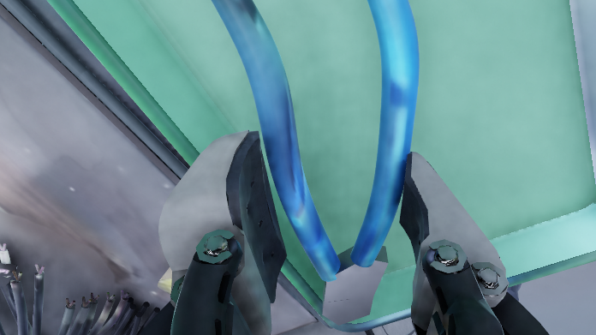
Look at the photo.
distance from fingertips to the spot at pixel column 98, row 246? In inches, please.
About 6.1 inches
